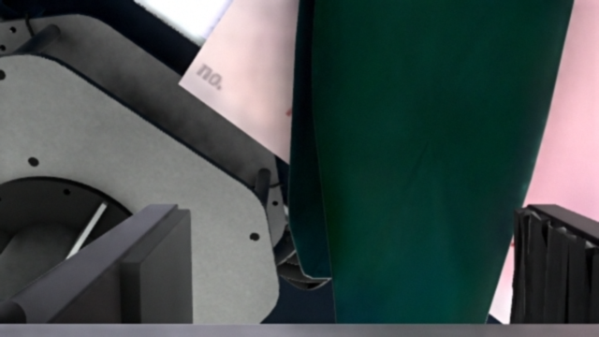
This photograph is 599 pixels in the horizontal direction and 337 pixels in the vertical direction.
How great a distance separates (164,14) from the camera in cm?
21.6

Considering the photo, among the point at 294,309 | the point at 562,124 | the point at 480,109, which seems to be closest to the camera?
the point at 480,109

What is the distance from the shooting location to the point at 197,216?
773 mm

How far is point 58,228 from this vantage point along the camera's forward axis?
2.503 ft

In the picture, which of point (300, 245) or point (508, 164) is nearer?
point (508, 164)

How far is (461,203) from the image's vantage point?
0.207 meters

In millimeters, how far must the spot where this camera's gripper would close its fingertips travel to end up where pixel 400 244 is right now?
69

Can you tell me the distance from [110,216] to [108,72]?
8.24 inches

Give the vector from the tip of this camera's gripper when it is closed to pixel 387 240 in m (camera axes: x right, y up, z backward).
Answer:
(0.017, -0.001, -0.066)

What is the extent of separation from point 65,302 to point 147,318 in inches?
1.05

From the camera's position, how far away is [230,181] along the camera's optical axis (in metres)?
0.747

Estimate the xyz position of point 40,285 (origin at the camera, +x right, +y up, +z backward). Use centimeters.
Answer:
(-3.3, -1.5, -8.2)

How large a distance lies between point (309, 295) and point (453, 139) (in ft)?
3.490

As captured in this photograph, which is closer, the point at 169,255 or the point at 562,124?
the point at 169,255

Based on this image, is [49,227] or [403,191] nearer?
[403,191]

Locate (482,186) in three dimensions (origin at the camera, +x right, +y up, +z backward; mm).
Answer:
(59, -6, -205)

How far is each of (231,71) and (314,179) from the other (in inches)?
1.89

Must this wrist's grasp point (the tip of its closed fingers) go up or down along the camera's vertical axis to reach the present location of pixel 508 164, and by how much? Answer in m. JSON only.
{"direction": "up", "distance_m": 0.024}

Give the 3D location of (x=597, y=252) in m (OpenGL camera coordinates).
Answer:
(0.049, -0.014, -0.104)

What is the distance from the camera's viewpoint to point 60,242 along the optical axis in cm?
74.4

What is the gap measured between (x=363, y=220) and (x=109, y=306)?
12.8 cm

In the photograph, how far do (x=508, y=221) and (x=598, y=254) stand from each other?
0.112 metres

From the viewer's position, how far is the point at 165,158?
0.734m

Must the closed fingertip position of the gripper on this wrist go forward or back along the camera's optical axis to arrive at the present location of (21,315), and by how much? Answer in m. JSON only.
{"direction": "back", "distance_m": 0.080}

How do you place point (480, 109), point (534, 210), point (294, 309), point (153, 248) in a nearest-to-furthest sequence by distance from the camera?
point (153, 248) < point (534, 210) < point (480, 109) < point (294, 309)

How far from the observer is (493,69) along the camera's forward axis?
191mm

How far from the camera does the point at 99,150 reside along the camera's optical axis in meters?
0.731
